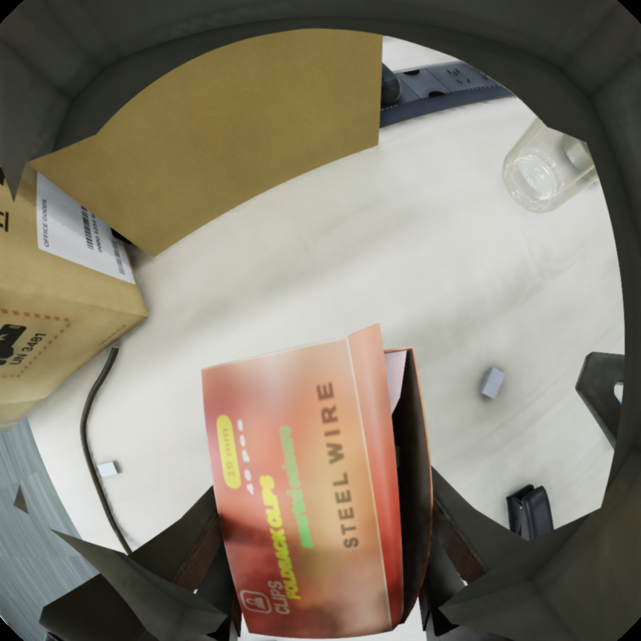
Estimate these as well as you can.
which one closer to camera, pixel (511, 273) or the red cardboard box at (281, 504)?
The red cardboard box at (281, 504)
which one closer to camera, pixel (364, 45) or the blue-grey staple strip at (493, 379)?
Pixel (364, 45)
which one closer to camera, pixel (602, 372) or the dark cord at (107, 365)?
Pixel (602, 372)
Depth estimate for pixel (340, 186), please. (Unit: cm)
Roughly 22.6 centimetres
camera to pixel (293, 265) distance pls
(Unit: cm)
Roughly 22.0 centimetres
